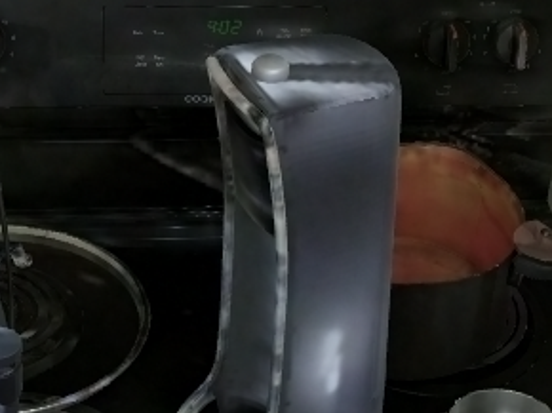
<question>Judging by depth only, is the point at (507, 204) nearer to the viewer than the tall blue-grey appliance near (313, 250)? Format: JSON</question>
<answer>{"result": false}</answer>
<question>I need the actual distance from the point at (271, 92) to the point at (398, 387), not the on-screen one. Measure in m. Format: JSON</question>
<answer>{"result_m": 0.45}</answer>
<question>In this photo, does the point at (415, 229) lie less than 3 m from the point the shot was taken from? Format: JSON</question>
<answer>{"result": true}</answer>
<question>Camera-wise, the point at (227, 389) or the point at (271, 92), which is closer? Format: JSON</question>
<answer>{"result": "point at (271, 92)"}</answer>
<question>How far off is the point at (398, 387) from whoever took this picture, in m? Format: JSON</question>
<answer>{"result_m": 1.87}</answer>
